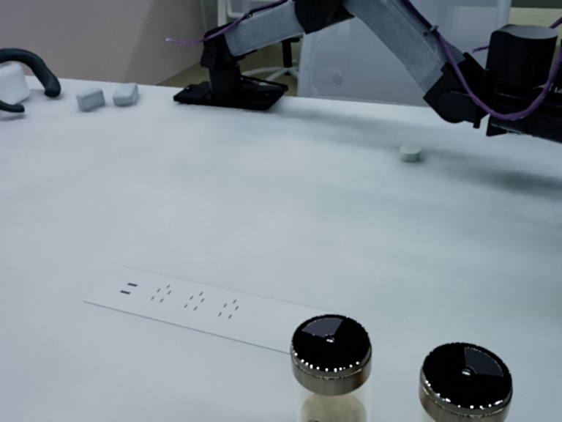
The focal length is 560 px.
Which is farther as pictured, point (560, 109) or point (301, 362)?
point (560, 109)

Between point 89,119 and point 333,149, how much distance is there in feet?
1.656

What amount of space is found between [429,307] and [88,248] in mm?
429

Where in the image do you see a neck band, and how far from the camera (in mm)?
(12, 80), 1187 mm

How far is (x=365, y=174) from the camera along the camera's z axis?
83.8cm

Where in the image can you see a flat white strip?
[189,311]

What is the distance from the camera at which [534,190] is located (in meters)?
0.763

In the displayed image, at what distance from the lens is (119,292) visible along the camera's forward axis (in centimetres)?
64.3

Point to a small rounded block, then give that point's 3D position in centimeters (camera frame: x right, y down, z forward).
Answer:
[97, 97], at (-37.2, -23.0, 114.7)

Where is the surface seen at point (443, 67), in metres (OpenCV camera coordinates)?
(0.212, -0.188, 0.738)

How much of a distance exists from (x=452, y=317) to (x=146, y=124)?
70.5 cm

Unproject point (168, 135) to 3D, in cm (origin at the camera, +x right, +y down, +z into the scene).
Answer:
(-20.1, -13.6, 101.3)

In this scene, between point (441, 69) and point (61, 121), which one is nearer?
point (441, 69)

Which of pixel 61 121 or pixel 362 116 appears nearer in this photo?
pixel 362 116

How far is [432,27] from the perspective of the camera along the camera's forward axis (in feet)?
2.484

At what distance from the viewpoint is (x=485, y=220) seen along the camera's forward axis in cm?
71.3

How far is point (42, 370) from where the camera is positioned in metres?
0.552

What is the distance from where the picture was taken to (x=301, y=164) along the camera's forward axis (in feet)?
2.883

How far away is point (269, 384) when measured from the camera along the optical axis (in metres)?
0.517

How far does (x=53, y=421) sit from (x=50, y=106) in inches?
33.19
